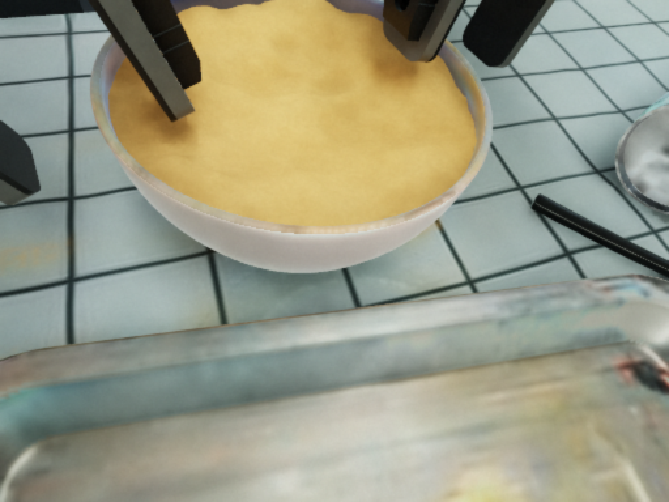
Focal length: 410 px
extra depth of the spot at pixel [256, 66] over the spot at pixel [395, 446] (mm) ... 21
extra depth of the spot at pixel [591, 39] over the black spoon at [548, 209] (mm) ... 92
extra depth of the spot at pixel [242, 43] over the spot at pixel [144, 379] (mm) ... 31
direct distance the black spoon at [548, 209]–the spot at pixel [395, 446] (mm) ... 121
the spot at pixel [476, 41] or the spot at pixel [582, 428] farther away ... spot at pixel [476, 41]
